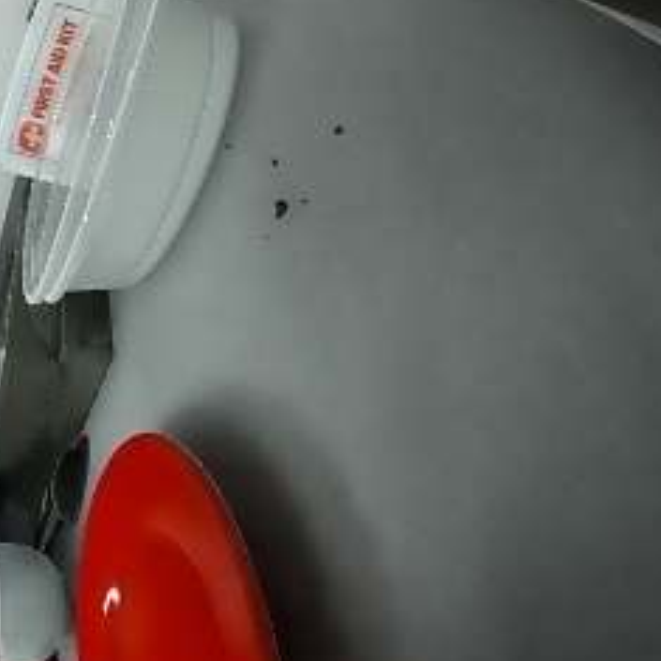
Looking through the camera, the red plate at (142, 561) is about 24cm away.
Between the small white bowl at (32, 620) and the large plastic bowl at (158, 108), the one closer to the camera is the large plastic bowl.
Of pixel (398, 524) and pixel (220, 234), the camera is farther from pixel (220, 234).
